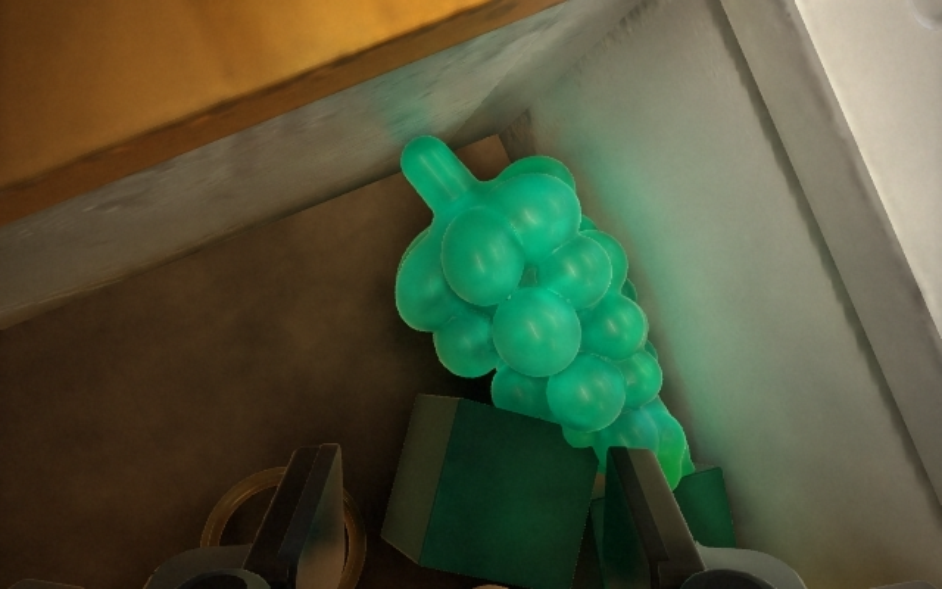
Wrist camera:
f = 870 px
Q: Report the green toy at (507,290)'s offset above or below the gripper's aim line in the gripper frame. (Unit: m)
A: Shift 0.035 m up.
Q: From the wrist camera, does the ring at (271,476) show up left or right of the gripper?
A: From what I can see, left.
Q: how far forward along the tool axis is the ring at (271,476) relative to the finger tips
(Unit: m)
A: Estimated 0.018 m.
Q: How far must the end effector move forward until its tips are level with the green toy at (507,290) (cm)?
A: Roughly 0.8 cm.
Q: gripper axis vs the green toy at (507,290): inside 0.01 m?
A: No.
